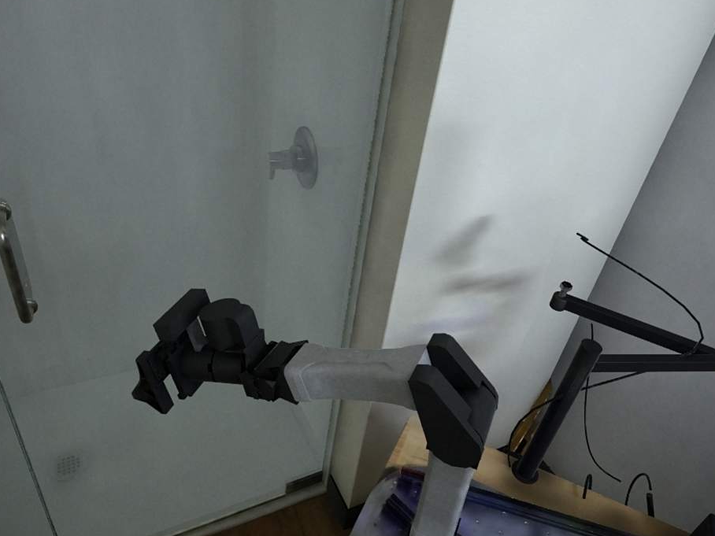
Operator: Could you estimate how far the spot at <238, 367> is from the camera (centimetres)? Return JSON.
Robot: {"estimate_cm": 73}
Operator: If I'm looking through this camera, how far away is the spot at <667, 462> (centimetres)? Return JSON.
Robot: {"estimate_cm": 145}
Operator: What's the camera's distance to the spot at <413, 325> (centimetres)? Return JSON.
Robot: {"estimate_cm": 128}
Operator: Estimate the distance between the camera and the spot at <560, 354>. [centimetres] Return JSON.
Robot: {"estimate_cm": 172}
